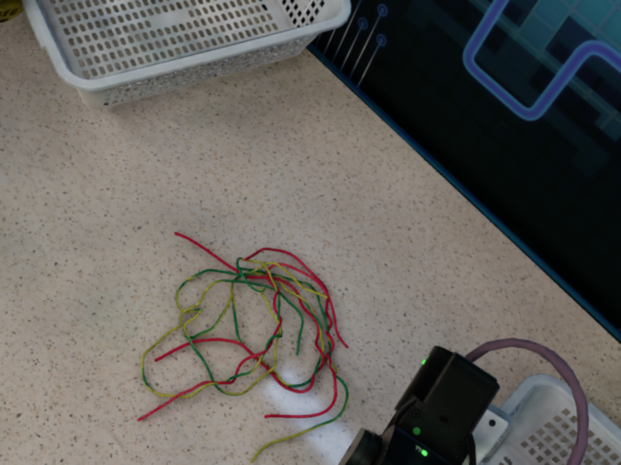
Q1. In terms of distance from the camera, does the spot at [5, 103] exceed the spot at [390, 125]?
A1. no

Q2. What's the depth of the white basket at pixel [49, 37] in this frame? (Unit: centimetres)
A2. 82.8

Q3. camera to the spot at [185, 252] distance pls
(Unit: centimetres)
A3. 94.4

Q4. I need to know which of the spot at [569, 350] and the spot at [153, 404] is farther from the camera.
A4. spot at [569, 350]

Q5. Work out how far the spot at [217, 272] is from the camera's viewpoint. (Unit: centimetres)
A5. 94.2

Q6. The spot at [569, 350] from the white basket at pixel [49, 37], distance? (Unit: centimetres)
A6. 71.9

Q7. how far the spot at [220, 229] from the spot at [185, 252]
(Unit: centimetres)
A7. 5.6

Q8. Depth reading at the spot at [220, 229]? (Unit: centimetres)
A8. 97.6

